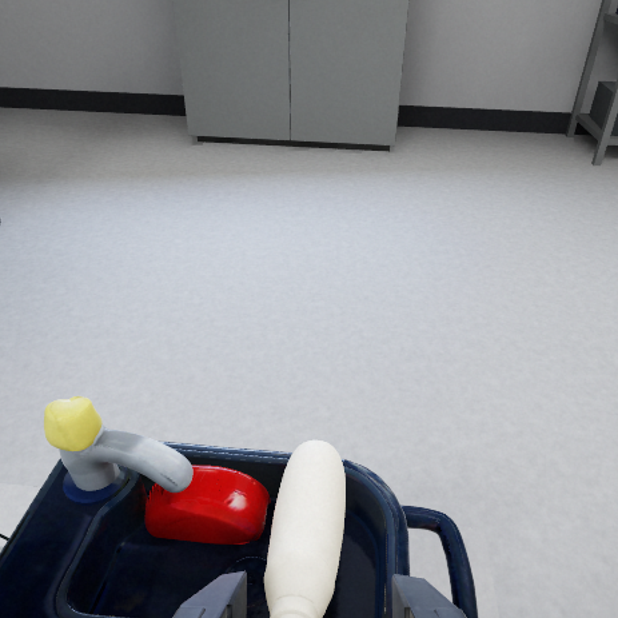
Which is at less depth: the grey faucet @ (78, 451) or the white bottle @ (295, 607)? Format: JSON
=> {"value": "white bottle"}
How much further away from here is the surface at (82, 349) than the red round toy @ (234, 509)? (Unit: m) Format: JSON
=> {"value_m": 0.9}
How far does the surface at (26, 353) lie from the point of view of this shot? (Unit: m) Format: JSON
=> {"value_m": 1.2}
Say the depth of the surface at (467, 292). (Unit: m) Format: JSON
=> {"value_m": 1.4}
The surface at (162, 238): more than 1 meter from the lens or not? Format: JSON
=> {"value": true}
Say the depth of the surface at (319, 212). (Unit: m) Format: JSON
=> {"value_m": 1.8}
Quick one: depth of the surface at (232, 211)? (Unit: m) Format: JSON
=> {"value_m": 1.8}
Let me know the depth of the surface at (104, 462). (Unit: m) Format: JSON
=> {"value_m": 0.3}
